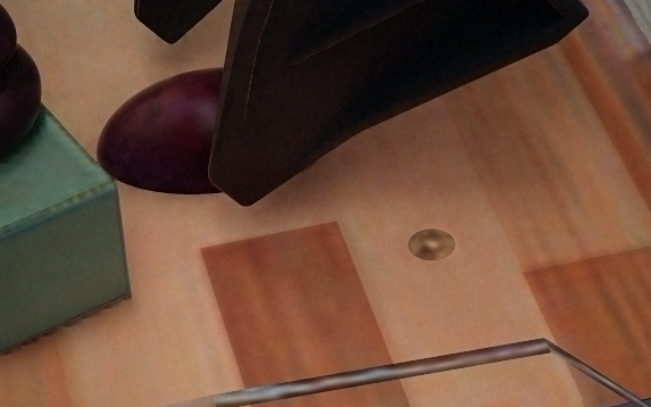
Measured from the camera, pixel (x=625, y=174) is 47 centimetres away.
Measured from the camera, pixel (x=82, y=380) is 44 centimetres away.
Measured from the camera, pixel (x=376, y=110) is 45 centimetres away.
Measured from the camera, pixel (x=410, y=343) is 44 centimetres away.
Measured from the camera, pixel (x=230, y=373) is 44 centimetres away.
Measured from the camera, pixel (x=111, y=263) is 44 centimetres away.
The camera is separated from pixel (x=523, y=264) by 46 centimetres.
